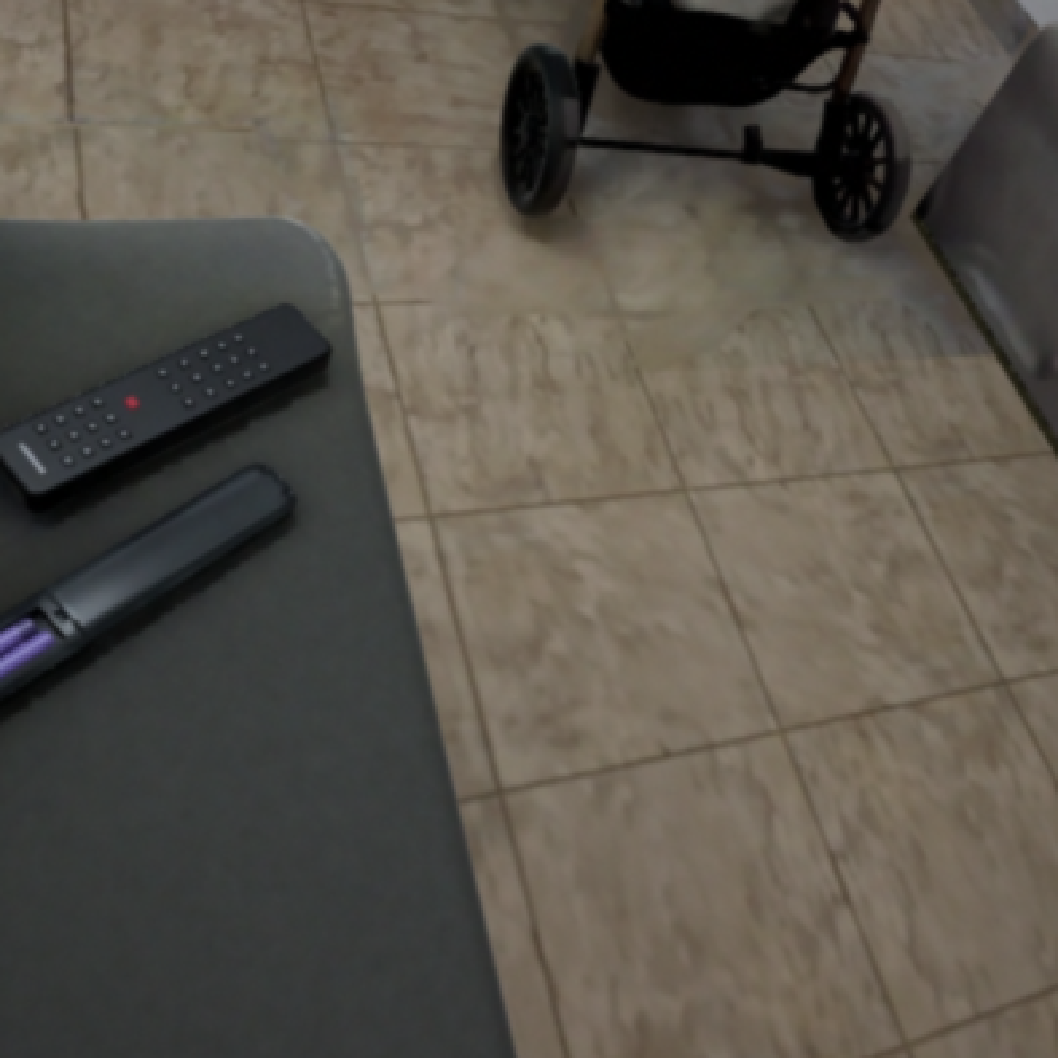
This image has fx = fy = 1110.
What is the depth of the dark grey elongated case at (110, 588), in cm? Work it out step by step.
Real span ≈ 4.0 cm
Opposite edges: (91, 559), (132, 622)
Span in pixels = sqrt((132 - 91)^2 + (622 - 559)^2) = 75 px
Depth = focal length * real span / span in pixels = 1110 * 4.0 / 75 = 59.2 cm
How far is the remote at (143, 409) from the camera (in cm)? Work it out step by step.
Real span ≈ 20.1 cm
Opposite edges: (4, 480), (313, 325)
Span in pixels = sqrt((313 - 4)^2 + (480 - 325)^2) = 346 px
Depth = focal length * real span / span in pixels = 1110 * 20.1 / 346 = 64.5 cm
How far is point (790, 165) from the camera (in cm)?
188.0
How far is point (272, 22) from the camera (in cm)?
184.7
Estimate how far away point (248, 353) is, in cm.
68.7
